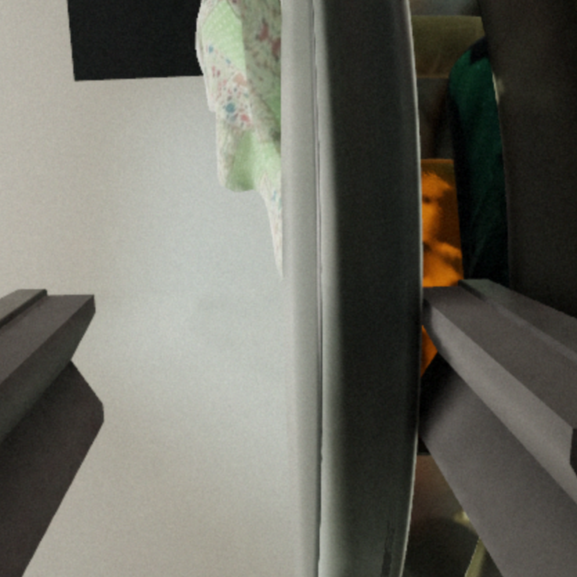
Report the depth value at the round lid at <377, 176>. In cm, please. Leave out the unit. 9.9
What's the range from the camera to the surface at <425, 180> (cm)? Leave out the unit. 21.7
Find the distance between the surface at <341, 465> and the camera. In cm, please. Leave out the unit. 10.4
